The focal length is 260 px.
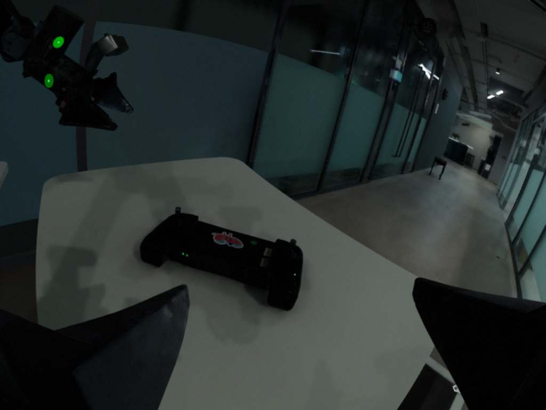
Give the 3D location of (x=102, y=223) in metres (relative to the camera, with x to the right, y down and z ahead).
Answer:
(-0.287, 0.032, 0.376)

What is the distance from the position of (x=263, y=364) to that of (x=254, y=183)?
476 mm

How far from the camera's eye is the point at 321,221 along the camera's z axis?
0.55 meters

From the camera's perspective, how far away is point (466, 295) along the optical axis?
66 mm

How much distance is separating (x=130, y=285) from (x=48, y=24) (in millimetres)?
388

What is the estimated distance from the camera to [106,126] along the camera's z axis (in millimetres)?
303

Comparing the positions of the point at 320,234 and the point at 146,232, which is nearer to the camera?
the point at 146,232

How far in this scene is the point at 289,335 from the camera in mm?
279

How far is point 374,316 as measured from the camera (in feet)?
1.07

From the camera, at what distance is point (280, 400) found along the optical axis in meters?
0.20

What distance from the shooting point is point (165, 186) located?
542 millimetres

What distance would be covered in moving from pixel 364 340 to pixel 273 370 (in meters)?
0.13

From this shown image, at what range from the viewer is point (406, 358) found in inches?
10.37

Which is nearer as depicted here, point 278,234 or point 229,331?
point 229,331

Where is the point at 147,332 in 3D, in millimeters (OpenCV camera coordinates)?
(-34, 35, 60)

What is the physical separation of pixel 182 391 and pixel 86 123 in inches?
13.62

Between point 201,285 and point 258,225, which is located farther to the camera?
point 258,225
